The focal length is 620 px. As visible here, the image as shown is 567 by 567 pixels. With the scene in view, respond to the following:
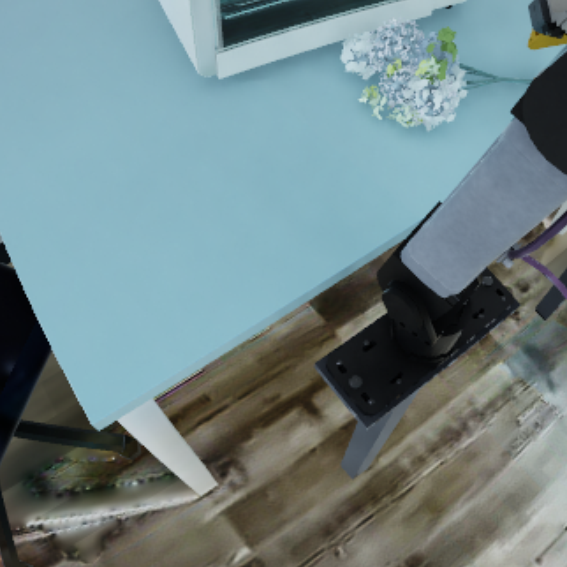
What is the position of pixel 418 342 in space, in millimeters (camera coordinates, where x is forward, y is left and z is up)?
(545, -121, -54)

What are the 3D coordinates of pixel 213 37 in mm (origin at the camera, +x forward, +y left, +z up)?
(700, 89, 294)

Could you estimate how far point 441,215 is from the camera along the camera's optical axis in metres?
0.400

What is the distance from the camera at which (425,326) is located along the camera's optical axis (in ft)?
1.607

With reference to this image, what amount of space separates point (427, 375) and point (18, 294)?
66.1 cm

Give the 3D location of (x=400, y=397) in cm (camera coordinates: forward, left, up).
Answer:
(56.8, -10.9, -10.8)

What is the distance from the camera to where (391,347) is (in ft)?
1.903

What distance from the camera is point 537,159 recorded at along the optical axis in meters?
0.287

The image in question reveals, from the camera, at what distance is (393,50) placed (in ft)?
2.306

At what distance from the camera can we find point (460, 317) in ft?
1.738

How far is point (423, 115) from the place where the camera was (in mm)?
697

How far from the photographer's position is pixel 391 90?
701 mm

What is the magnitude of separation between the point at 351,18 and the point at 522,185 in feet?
1.731

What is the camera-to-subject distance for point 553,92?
0.779ft

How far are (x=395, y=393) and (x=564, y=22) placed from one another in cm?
44.5
